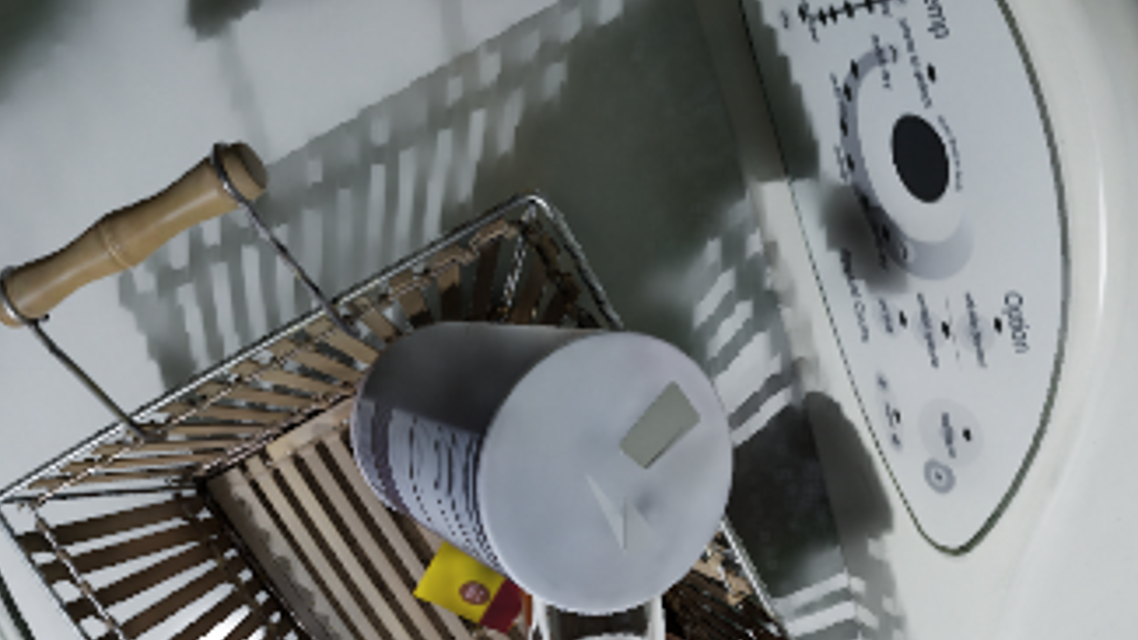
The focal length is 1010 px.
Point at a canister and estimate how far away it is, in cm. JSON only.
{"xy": [621, 449], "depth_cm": 29.0}
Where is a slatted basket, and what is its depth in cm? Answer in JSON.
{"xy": [323, 568], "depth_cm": 46.1}
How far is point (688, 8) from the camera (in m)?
0.435
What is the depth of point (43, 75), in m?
0.424
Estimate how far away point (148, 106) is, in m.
0.430
